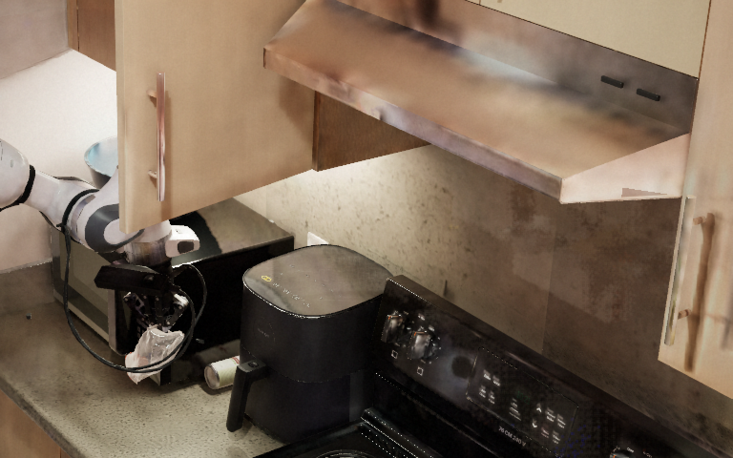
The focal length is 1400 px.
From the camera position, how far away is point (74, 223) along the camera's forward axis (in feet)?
7.827

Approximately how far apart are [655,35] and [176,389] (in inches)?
57.50

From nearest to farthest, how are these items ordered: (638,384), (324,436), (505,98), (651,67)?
(651,67) < (505,98) < (638,384) < (324,436)

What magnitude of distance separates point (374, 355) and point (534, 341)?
1.049 ft

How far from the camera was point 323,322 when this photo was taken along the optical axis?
2554 mm

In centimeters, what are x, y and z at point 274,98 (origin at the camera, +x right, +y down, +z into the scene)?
(-14.9, -21.1, 227.3)

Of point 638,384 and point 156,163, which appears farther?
point 638,384

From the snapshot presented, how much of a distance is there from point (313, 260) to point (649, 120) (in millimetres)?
1109

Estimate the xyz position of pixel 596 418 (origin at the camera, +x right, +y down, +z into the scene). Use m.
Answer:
(0.364, 0.299, 2.214)

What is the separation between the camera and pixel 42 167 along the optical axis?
10.011 ft

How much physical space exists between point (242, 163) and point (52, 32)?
34.70 inches

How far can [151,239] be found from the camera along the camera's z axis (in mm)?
2451

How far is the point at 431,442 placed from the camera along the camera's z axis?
2555 mm

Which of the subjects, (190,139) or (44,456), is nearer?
(190,139)

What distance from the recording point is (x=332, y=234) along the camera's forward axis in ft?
9.476

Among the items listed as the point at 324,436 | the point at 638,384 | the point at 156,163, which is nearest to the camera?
the point at 156,163

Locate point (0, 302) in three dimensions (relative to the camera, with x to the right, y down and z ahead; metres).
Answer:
(-0.805, 0.163, 3.087)

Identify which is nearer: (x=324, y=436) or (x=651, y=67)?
(x=651, y=67)

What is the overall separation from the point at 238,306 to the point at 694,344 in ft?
4.180

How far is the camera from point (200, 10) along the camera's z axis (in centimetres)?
209.1

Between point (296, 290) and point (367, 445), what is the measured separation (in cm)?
31.7

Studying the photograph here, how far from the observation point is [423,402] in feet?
8.408

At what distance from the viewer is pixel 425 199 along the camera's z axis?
8.602 ft
